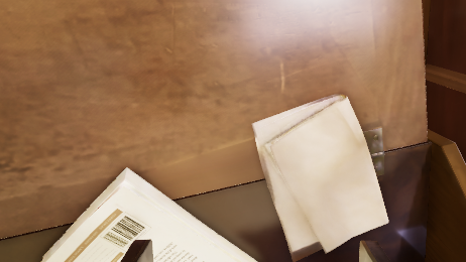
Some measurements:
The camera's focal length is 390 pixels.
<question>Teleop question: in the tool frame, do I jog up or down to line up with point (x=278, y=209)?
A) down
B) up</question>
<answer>A)</answer>
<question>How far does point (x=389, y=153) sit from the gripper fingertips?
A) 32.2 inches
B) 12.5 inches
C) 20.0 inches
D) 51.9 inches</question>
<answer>B)</answer>
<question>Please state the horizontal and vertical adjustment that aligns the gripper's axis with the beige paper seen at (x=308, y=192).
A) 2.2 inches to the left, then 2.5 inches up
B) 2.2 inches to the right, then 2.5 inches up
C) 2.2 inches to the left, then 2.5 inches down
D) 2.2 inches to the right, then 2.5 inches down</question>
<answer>D)</answer>
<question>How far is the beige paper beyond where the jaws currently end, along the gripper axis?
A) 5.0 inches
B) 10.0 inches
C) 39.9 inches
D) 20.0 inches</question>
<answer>B)</answer>
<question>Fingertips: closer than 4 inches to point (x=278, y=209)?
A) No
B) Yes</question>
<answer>A)</answer>
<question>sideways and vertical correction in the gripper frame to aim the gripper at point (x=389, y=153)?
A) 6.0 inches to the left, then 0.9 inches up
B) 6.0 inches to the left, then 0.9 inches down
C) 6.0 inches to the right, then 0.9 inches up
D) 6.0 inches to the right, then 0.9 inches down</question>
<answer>D)</answer>
